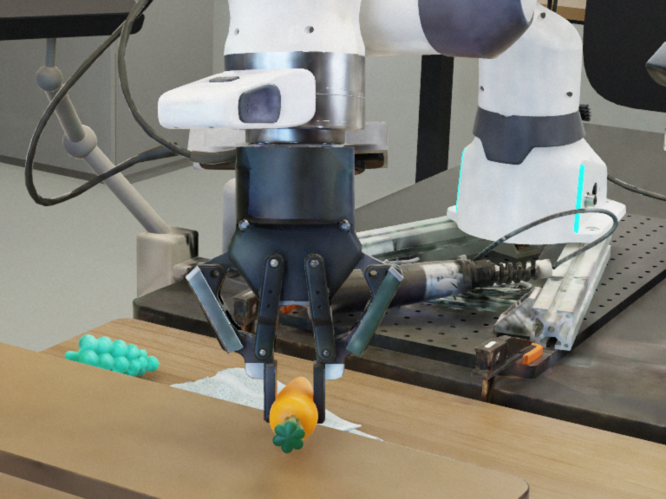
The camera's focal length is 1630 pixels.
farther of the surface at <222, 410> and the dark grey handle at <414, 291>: dark grey handle at <414, 291>
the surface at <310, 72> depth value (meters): 1.0
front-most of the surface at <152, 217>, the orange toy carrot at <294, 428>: orange toy carrot at <294, 428>
